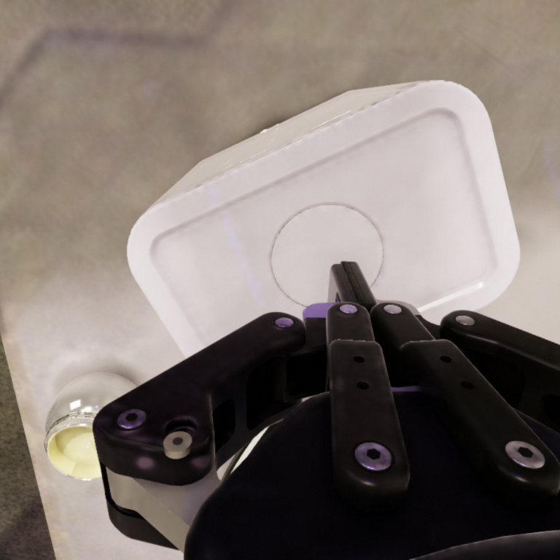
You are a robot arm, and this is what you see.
Does the spot at <219, 257> lie beyond 110 millimetres of the camera?
Yes.
Does the spot at <334, 410> lie beyond 63 millimetres of the camera?
Yes.
Does the spot at <521, 431> lie beyond 60 millimetres of the camera?
Yes.
Does the spot at <252, 89> lie beyond 200 millimetres of the camera?
Yes.
Does the spot at <117, 289> lie beyond 500 millimetres of the camera?
No.
Does the spot at <34, 197> lie beyond 700 millimetres of the camera?
No.
